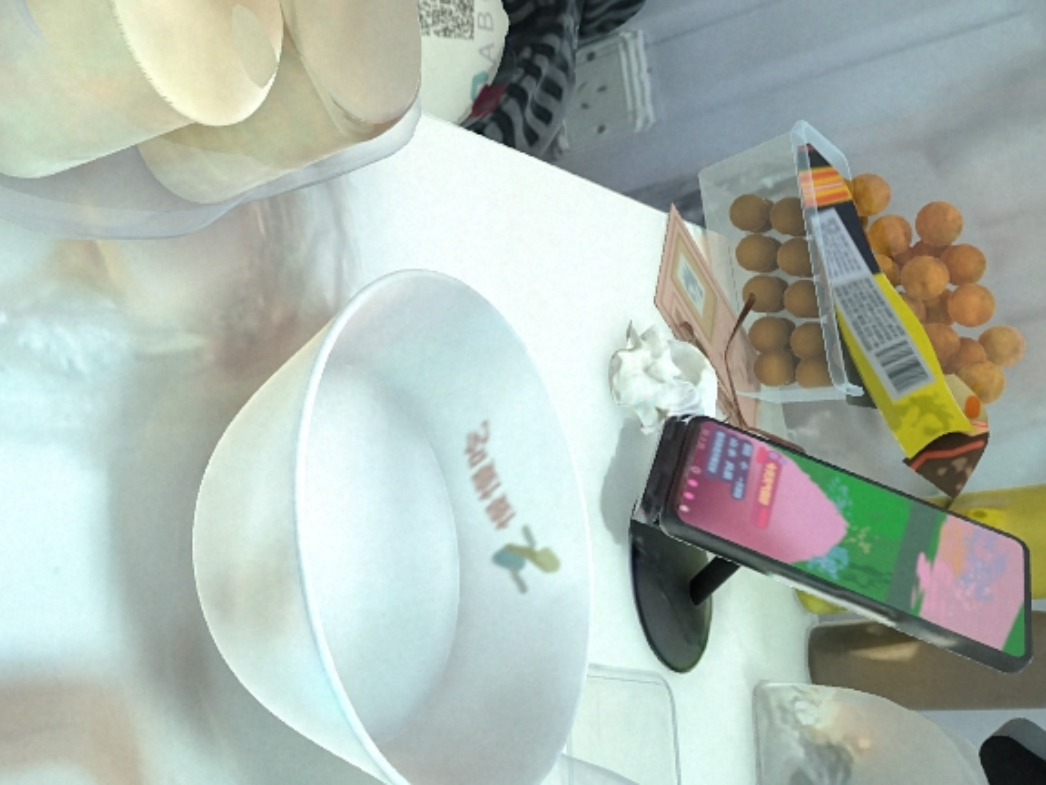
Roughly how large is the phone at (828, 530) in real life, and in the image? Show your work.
True size ~ 16.5 cm
Edge pixels: (673, 467), (1031, 613)
Apparent size = sqrt((1031 - 673)**2 + (613 - 467)**2) = 387 px
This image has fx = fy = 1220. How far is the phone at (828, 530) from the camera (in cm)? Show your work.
Distance = focal length * true size / apparent size = 1220 * 16.5 / 387 = 52.0 cm
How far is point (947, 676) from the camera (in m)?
0.719
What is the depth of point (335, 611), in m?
0.334
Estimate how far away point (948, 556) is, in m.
0.551
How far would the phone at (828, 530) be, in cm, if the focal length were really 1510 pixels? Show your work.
Distance = focal length * true size / apparent size = 1510 * 16.5 / 387 = 64.4 cm
